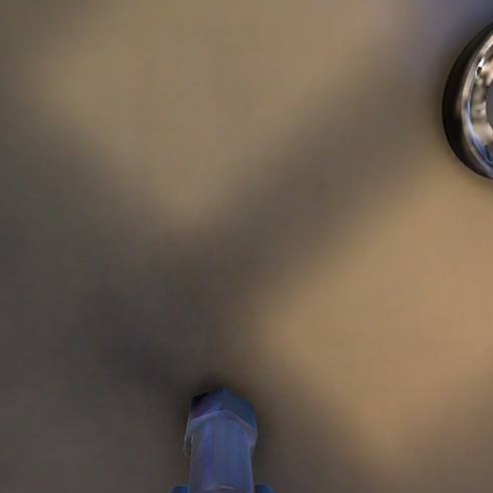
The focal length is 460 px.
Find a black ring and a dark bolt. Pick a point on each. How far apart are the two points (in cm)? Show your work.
Black ring: at (462, 118), depth ≈ 10.2 cm
Dark bolt: at (221, 456), depth ≈ 10.8 cm
Gap in the image plane ≈ 9.3 cm
Depth gap = 10.8 - 10.2 = 0.6 cm
Total distance = √(gap in the image plane² + depth gap²) = √(9.3² + 0.6²) = 9.3 cm
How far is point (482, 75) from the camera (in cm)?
10.6
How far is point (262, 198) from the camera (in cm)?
11.6
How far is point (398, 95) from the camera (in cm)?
10.9
